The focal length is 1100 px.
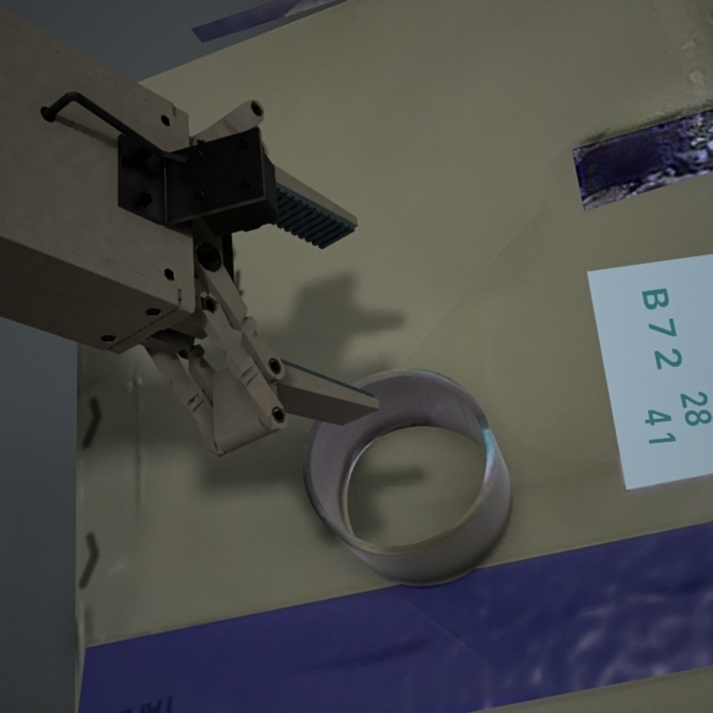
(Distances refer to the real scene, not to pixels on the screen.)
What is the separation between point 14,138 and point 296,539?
275 mm

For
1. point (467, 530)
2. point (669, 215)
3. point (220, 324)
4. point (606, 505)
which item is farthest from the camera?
point (669, 215)

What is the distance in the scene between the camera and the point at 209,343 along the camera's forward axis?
0.594 metres

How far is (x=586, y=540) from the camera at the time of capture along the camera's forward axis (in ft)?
1.627

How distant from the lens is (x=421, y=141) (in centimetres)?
60.6

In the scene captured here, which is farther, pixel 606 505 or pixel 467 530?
pixel 606 505

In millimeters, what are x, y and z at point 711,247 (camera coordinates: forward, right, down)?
(534, 173, -53)

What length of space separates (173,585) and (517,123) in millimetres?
303

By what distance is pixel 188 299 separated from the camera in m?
0.350

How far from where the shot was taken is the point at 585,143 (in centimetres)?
57.6

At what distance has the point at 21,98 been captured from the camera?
32.6cm

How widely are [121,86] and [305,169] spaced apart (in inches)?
10.38

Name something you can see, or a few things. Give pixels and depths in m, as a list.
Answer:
- pale empty tape ring [420, 407]: 0.521 m

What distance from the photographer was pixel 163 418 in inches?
23.00

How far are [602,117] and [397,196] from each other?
4.57 inches

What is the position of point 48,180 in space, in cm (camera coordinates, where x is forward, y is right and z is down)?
(32.2, -9.1, -5.2)

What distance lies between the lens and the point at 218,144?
35.8cm

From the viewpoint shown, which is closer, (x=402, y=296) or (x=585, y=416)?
(x=585, y=416)
